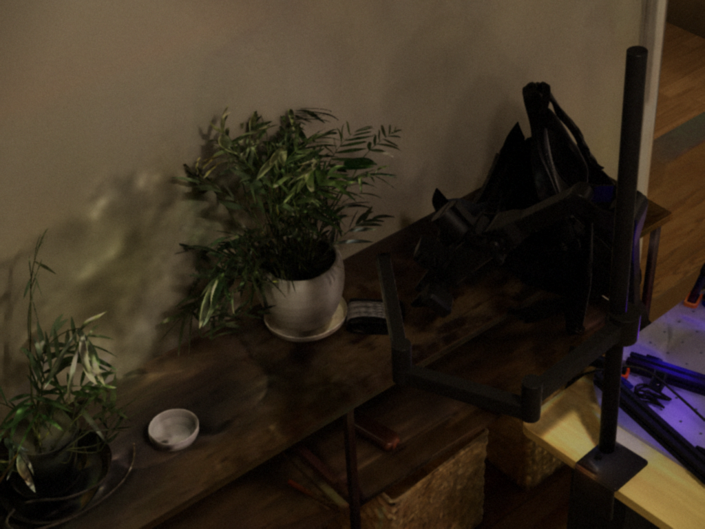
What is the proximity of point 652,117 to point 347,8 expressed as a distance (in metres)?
1.149

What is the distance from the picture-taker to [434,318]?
2.634 m

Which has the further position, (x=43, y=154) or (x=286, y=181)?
(x=286, y=181)

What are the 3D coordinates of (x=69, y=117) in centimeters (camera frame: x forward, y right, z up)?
(220.7, -47.7, 24.8)

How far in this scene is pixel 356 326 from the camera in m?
2.616

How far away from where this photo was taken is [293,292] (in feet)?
8.189

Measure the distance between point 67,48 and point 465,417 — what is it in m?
1.221

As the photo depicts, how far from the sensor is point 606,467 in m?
2.107

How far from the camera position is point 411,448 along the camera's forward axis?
9.157 feet

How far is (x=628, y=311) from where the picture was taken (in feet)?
6.414

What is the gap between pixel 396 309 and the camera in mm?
1998

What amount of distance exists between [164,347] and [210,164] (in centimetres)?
40.2

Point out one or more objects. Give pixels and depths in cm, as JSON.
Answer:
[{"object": "small white bowl", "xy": [179, 426], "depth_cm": 242.4}, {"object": "small potted plant", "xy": [55, 432], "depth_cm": 230.5}, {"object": "green plant", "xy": [285, 278], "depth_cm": 243.8}]

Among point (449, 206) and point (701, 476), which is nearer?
point (701, 476)

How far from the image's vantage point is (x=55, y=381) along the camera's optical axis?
2212mm

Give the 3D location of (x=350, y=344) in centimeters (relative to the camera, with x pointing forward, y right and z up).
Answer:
(258.6, -0.5, -15.7)

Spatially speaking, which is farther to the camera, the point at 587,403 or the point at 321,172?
the point at 321,172

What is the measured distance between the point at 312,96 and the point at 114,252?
49.0 cm
